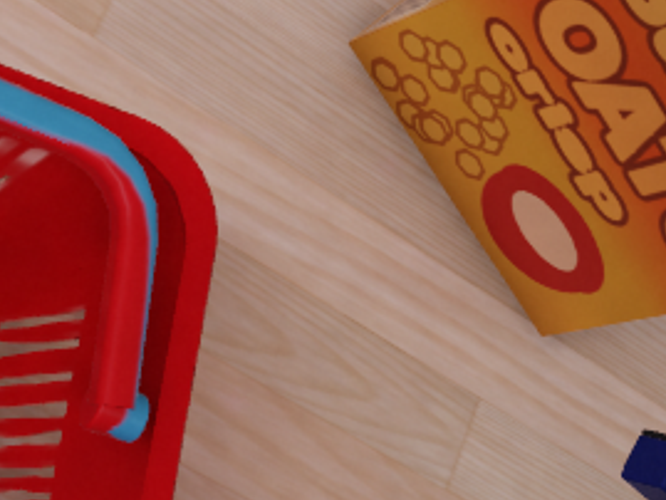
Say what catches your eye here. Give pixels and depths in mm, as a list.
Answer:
- red basket (122,231): 418 mm

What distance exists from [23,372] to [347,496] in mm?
178

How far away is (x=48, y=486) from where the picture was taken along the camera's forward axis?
0.447 m

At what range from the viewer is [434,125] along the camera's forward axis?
642 millimetres

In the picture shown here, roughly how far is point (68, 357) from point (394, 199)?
214 mm

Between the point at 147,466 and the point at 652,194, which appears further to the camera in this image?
the point at 652,194

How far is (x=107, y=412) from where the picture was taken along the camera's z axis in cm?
41.0

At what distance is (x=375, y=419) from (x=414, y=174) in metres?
0.088

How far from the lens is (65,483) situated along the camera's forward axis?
1.451 feet

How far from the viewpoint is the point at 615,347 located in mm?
694

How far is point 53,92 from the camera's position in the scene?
16.58 inches

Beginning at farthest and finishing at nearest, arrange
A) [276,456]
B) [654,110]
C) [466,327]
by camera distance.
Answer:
1. [466,327]
2. [276,456]
3. [654,110]

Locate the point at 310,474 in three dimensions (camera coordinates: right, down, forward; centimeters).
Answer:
(-0.7, 7.3, 61.5)

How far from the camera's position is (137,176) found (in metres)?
0.420

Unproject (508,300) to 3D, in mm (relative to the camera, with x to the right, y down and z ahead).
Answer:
(63, 18, 669)

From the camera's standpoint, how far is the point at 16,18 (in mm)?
582

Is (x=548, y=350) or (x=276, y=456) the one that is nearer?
(x=276, y=456)

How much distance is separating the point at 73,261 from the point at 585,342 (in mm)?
270
